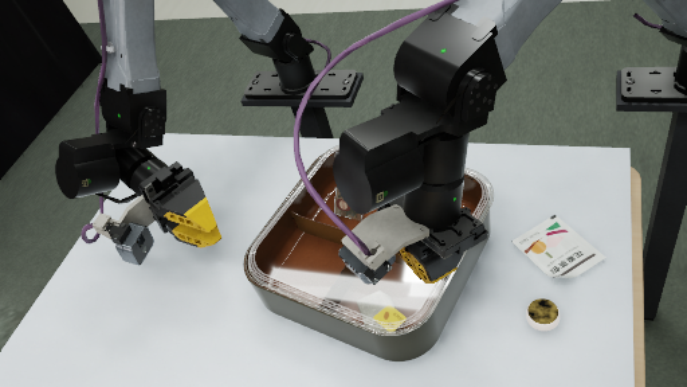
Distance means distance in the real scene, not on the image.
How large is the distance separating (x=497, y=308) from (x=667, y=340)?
73.1 cm

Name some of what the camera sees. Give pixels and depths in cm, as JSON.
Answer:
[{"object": "white printed packet", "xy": [548, 241], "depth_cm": 75.6}, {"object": "divided tray", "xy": [344, 332], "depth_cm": 70.0}, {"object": "short cylinder", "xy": [545, 308], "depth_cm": 68.7}]

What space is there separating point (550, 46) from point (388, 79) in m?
0.531

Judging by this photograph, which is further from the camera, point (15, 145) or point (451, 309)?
point (15, 145)

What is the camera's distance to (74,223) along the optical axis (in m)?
1.901

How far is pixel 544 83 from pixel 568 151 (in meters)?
1.074

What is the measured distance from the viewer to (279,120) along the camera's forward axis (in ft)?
6.639

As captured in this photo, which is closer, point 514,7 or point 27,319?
point 514,7

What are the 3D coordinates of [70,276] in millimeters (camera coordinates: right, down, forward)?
(-406, 123, 910)

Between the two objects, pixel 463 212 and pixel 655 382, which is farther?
pixel 655 382

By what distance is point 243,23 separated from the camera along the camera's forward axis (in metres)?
0.918

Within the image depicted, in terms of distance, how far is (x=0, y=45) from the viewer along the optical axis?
81.95 inches

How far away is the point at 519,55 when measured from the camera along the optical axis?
1971 mm

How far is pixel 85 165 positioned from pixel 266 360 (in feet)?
1.095

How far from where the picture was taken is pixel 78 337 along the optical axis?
82.7cm

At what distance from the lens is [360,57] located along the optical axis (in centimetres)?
216.6

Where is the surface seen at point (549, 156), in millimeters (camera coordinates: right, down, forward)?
(289, -52, 858)

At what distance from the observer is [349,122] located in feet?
6.346
